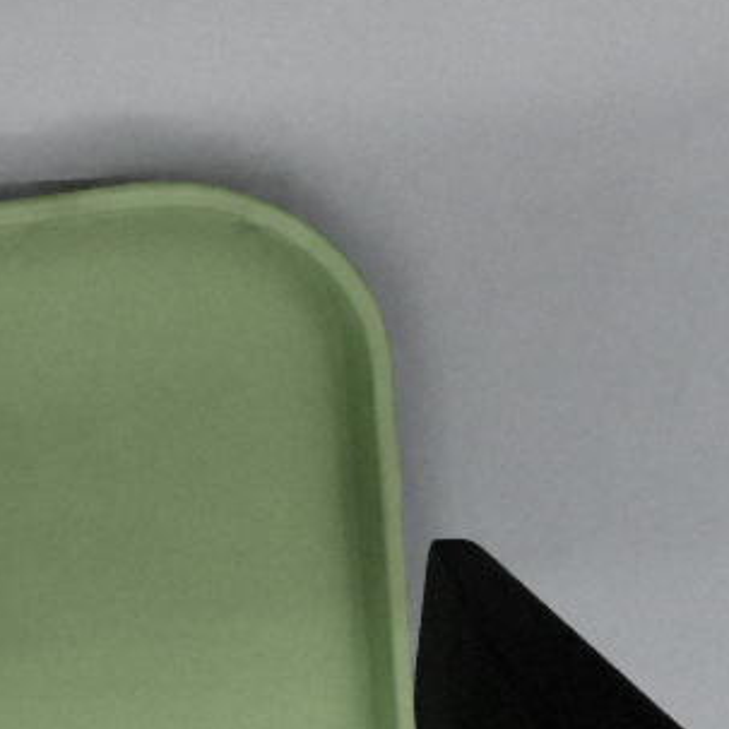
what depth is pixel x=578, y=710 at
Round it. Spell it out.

Nine centimetres.

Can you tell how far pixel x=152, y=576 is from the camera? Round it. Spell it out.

Twenty-nine centimetres.

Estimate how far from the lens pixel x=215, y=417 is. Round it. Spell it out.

Twenty-eight centimetres.

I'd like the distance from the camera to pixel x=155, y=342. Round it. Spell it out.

Twenty-seven centimetres.

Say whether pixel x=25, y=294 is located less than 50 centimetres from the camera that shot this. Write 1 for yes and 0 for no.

1

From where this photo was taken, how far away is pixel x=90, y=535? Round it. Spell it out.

Twenty-eight centimetres.

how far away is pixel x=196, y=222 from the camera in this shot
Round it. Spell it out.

Twenty-six centimetres.

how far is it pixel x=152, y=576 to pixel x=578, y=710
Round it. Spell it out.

Twenty-one centimetres.

